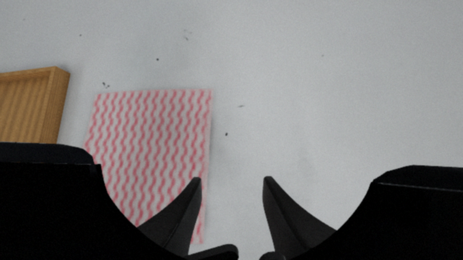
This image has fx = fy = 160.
The TCP must translate sideways to align with the wooden tray at x=53, y=82, by 0.317 m to the left.
Horizontally, the spot at pixel x=39, y=129 is offset from the gripper to the left.
In image space, the end effector points at the wooden tray at x=53, y=82 after moving up.
